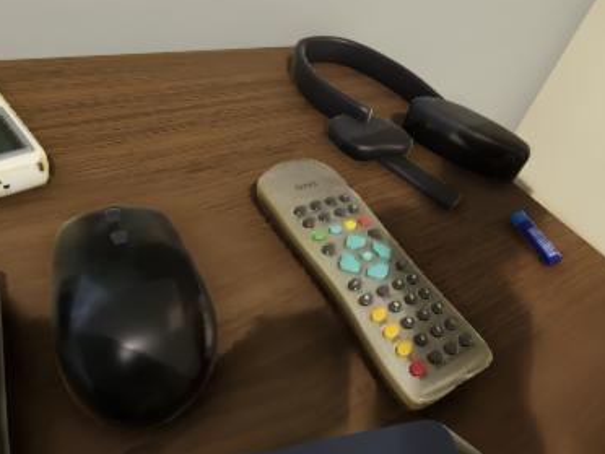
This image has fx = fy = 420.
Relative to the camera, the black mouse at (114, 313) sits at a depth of 15.9 centimetres.
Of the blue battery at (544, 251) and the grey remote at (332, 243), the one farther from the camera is the blue battery.
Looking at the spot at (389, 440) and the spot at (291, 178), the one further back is the spot at (291, 178).
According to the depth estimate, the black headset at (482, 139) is 31.0 centimetres from the camera.
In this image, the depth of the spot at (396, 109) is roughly 38.4 centimetres.
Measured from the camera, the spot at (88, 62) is 34.5 centimetres away.
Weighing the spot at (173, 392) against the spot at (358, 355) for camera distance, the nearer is the spot at (173, 392).
